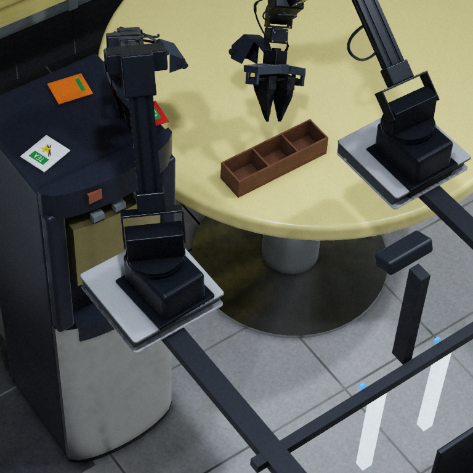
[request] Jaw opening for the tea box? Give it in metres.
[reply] approximately 0.09 meters
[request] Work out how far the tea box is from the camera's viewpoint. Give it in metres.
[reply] approximately 3.14 meters
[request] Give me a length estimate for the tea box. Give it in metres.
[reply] approximately 0.25 meters
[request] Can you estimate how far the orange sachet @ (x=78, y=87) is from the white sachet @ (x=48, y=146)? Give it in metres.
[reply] approximately 0.17 meters
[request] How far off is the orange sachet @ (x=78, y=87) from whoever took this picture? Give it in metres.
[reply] approximately 2.87 meters
